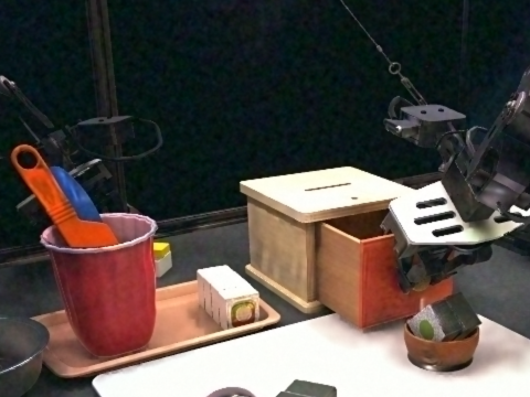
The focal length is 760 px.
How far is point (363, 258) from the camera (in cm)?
70.8
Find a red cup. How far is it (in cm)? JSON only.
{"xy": [119, 283], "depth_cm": 65.8}
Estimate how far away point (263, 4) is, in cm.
104.2
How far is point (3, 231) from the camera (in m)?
0.920
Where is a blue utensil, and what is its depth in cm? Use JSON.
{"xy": [72, 194], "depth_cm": 69.6}
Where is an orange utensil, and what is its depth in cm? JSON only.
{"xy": [44, 188], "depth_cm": 67.7}
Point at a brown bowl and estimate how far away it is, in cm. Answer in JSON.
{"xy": [417, 356], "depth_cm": 66.6}
